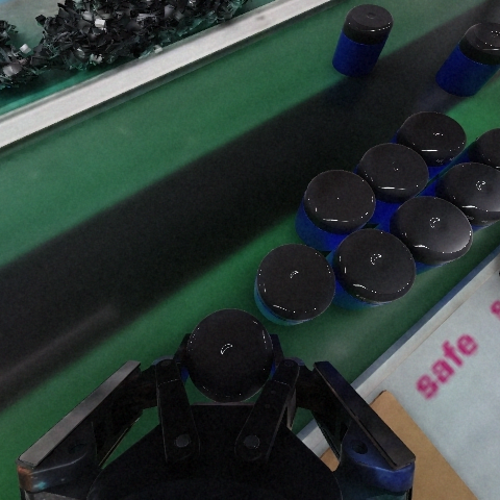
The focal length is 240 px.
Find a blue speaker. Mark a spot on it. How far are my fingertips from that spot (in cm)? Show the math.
Where the fingertips would meet: at (232, 343), depth: about 18.8 cm
Blue speaker: at (224, 355), depth: about 15.4 cm
Ahead = object depth - fingertip depth = 15.4 - 18.8 = -3.4 cm
Right of the fingertips: about -0.3 cm
Down from the fingertips: about -0.5 cm
Straight-line distance = sqrt(ahead^2 + right^2 + down^2) = sqrt((-3.4)^2 + (-0.3)^2 + (-0.5)^2) = 3.4 cm
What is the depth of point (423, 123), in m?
0.23
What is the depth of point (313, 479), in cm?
7.9
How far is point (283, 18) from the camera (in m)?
0.36
